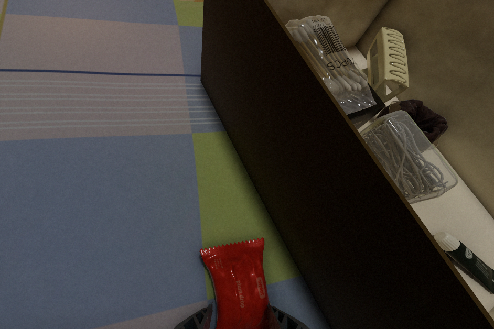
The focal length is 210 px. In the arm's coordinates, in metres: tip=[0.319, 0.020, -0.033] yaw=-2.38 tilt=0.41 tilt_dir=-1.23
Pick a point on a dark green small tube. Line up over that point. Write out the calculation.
Dark green small tube: pixel (471, 259)
Where the gripper would land: (236, 293)
Offset right in the image: about 0.226 m
Offset up in the image: about 0.027 m
Image right, in the arm's axes = (cos(yaw), sin(yaw)) = (cos(-2.38), sin(-2.38)) = (-0.724, -0.690)
Image up, in the arm's axes = (-sin(yaw), cos(yaw)) = (0.690, -0.724)
Move = offset right * image right + offset up * image up = 0.226 * (-0.724, -0.690) + 0.027 * (0.690, -0.724) = (-0.145, -0.175) m
Target = tip + move = (0.319, 0.020) + (-0.145, -0.175) = (0.174, -0.155) m
Length of the move = sqrt((-0.145)^2 + (-0.175)^2) = 0.227 m
Lined up to begin with (within 0.02 m)? 0.227 >= 0.02, so no
